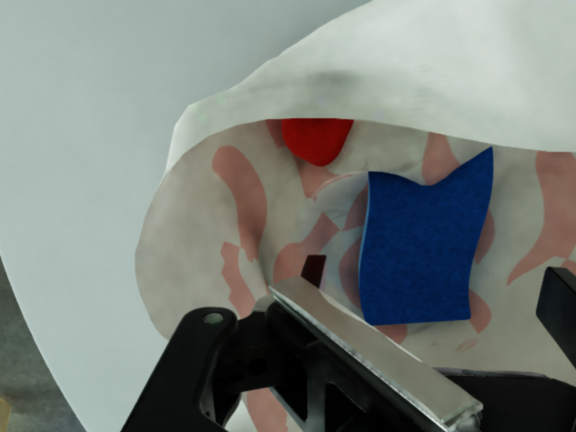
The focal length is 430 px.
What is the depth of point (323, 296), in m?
0.106
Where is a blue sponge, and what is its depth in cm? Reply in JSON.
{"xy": [431, 226], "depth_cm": 22.6}
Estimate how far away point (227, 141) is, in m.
0.201
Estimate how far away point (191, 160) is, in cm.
17.5
